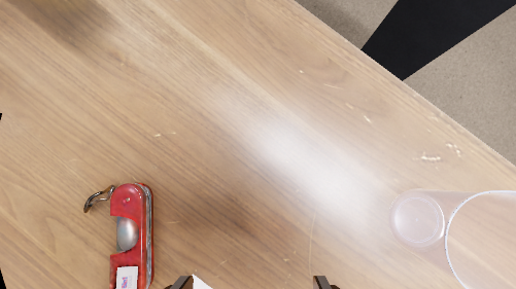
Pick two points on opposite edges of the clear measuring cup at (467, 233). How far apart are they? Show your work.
Physical span ≈ 6.9 cm
Edges: (466, 288), (468, 191)
Apparent span = √((468 - 466)² + (288 - 191)²) = 97 px
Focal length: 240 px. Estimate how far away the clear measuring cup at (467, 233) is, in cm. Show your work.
Depth = focal length · physical span / apparent span = 240 · 6.9 / 97 = 17.1 cm
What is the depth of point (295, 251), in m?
0.260
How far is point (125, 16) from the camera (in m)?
0.286
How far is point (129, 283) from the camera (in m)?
0.230
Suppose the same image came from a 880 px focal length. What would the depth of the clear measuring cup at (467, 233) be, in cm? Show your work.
Depth = focal length · physical span / apparent span = 880 · 6.9 / 97 = 62.6 cm
